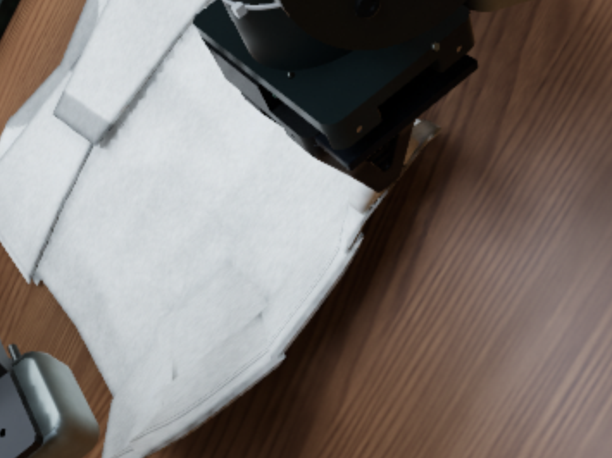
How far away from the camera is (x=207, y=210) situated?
1.592 ft

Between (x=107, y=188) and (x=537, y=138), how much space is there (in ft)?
1.070

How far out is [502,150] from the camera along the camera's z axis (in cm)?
39.8

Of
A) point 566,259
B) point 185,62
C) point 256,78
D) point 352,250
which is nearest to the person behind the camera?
point 256,78

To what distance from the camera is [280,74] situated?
239mm

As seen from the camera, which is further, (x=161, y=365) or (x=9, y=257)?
(x=9, y=257)

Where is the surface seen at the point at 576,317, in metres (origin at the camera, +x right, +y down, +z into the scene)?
(0.142, 0.046, 0.368)

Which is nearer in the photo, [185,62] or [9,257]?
[185,62]

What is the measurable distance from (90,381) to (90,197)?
145 mm

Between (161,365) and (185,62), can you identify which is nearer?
(161,365)

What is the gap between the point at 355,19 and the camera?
0.139 m

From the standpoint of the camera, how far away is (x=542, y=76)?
39.2cm

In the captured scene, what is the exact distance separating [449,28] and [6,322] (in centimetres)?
49.1

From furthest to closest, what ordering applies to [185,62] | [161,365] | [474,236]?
[185,62]
[161,365]
[474,236]

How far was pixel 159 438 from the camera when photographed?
0.342 metres

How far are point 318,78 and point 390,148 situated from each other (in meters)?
0.082

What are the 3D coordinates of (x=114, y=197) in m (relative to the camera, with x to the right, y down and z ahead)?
(-0.152, -0.026, 0.531)

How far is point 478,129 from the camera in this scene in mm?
406

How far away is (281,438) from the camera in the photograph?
0.439m

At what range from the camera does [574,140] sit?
1.246 ft

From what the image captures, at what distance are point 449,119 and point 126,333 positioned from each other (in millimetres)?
275

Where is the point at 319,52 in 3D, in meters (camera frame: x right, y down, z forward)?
(0.005, -0.061, 0.230)

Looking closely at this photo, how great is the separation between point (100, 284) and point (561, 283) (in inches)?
13.14
